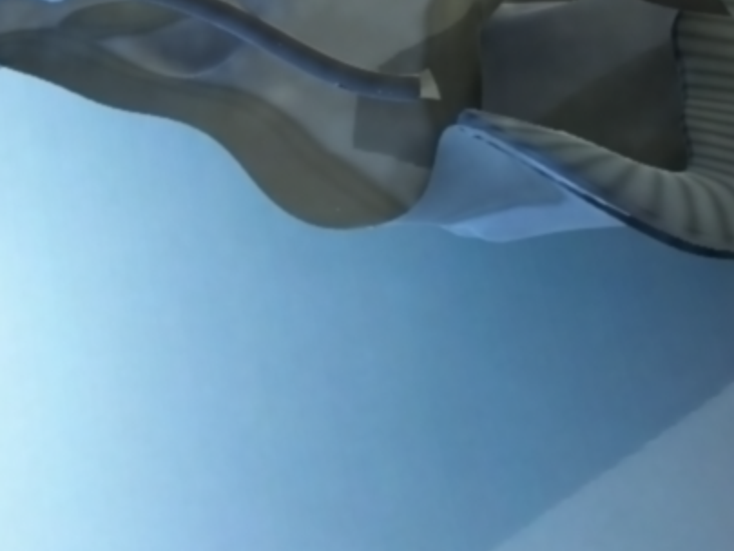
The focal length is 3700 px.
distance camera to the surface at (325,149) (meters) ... 0.42
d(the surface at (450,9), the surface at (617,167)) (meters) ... 0.06
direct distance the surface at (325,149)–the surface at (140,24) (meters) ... 0.04
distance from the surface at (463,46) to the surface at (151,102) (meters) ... 0.04
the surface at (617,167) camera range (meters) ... 0.39
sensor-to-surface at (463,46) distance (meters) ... 0.45
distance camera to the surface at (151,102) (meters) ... 0.44
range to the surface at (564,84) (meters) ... 0.48
